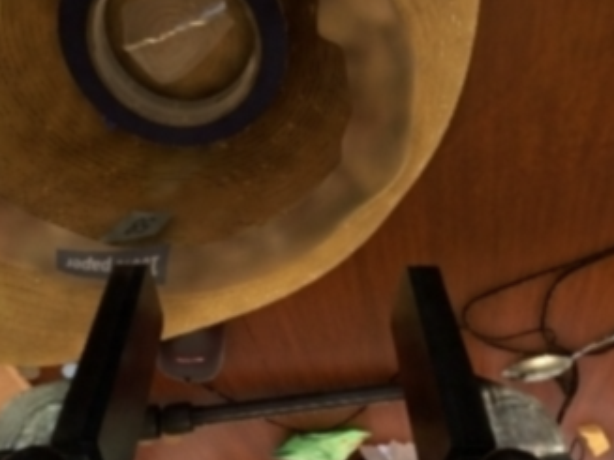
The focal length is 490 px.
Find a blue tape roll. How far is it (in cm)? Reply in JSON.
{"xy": [160, 126], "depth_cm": 25.9}
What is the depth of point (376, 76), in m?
0.177
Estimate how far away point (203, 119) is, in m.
0.258
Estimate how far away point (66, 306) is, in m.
0.233
